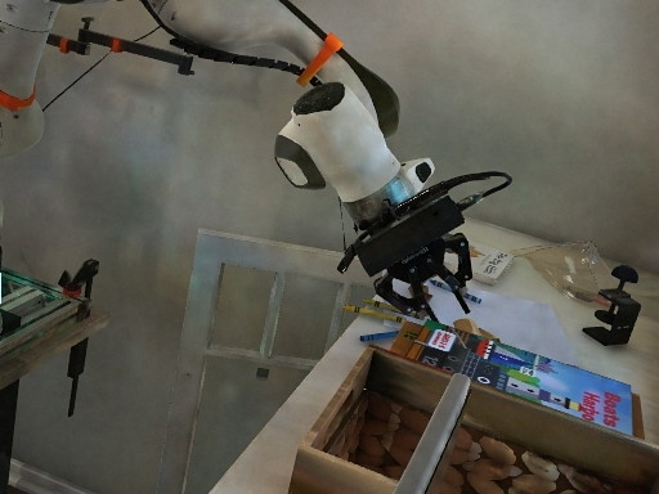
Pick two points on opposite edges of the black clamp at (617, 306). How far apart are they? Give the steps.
True span ≈ 12.3 cm
Opposite edges: (601, 344), (634, 269)
Apparent span = sqrt((634 - 601)^2 + (344 - 269)^2) = 82 px
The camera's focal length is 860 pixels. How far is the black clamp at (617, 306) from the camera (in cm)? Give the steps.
Depth = focal length * true span / apparent span = 860 * 12.3 / 82 = 129.0 cm
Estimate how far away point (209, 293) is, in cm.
172.9
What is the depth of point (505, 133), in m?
1.71
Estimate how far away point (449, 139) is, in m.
1.75
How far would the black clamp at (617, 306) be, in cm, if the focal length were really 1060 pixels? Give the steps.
Depth = focal length * true span / apparent span = 1060 * 12.3 / 82 = 159.0 cm
